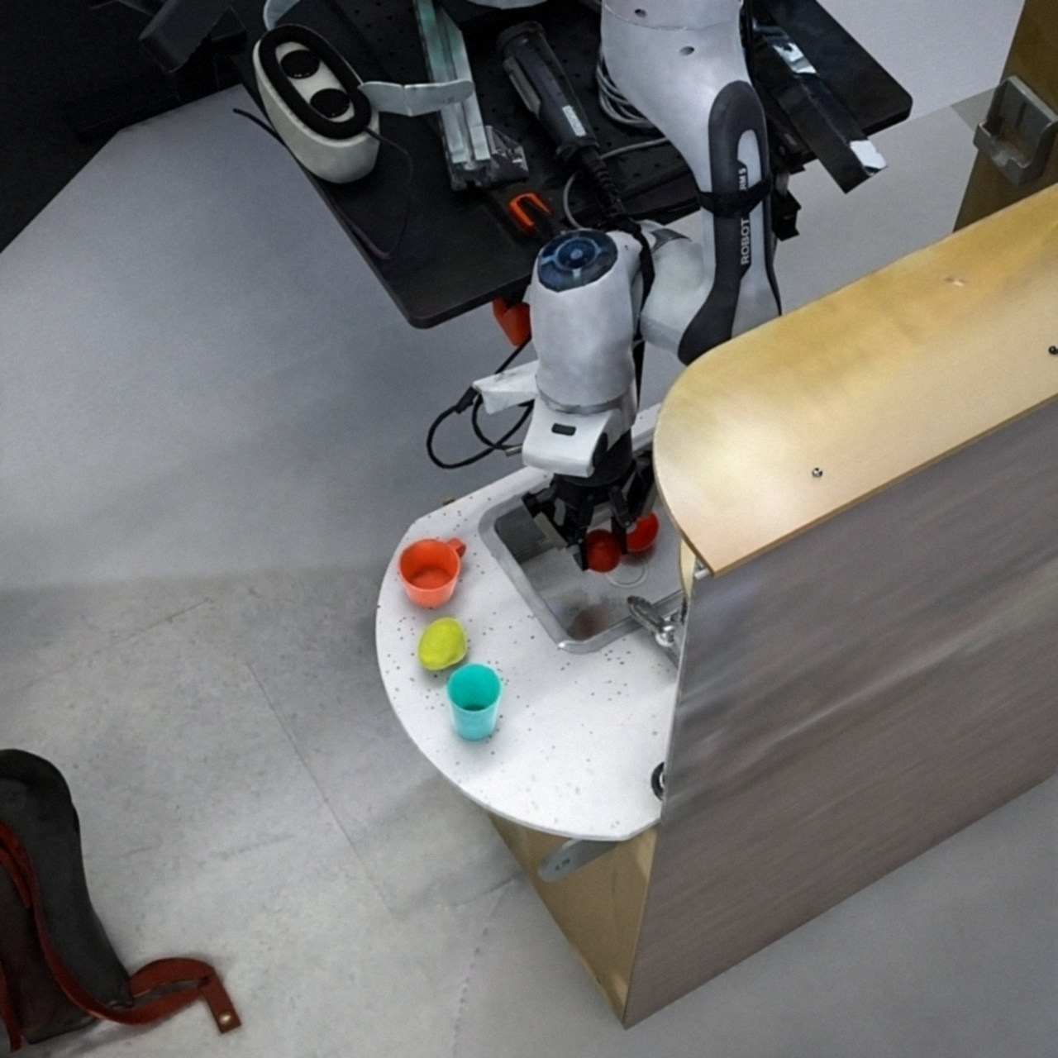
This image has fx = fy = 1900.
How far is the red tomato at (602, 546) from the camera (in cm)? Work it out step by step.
True size ≈ 4.2 cm
Opposite edges: (600, 529), (607, 571)
Apparent size = √((607 − 600)² + (571 − 529)²) = 43 px
Distance = focal length × true size ÷ apparent size = 1900 × 4.2 ÷ 43 = 185.6 cm
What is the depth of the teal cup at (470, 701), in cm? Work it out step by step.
True size ≈ 4.5 cm
Opposite edges: (448, 697), (497, 707)
Apparent size = √((497 − 448)² + (707 − 697)²) = 50 px
Distance = focal length × true size ÷ apparent size = 1900 × 4.5 ÷ 50 = 171.0 cm
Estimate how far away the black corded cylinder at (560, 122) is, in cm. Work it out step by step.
True size ≈ 4.2 cm
Opposite edges: (546, 130), (584, 111)
Apparent size = √((584 − 546)² + (130 − 111)²) = 42 px
Distance = focal length × true size ÷ apparent size = 1900 × 4.2 ÷ 42 = 190.0 cm
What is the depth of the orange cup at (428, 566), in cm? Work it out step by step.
True size ≈ 6.3 cm
Opposite edges: (417, 604), (436, 539)
Apparent size = √((436 − 417)² + (604 − 539)²) = 68 px
Distance = focal length × true size ÷ apparent size = 1900 × 6.3 ÷ 68 = 176.0 cm
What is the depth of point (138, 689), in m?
2.380
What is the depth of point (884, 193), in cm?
287.2
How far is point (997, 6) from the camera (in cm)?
310.6
